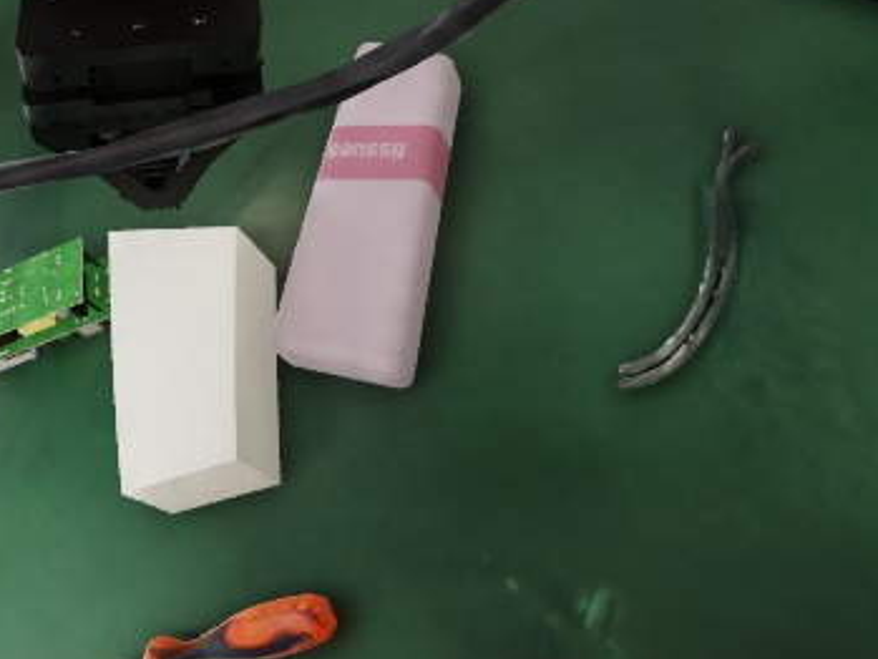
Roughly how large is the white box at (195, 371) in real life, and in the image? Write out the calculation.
Real span ≈ 12.0 cm
Opposite edges: (191, 229), (199, 505)
Apparent span = √((199 − 191)² + (505 − 229)²) = 276 px
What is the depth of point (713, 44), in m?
0.423
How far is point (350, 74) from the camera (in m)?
0.166
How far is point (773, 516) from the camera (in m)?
0.348
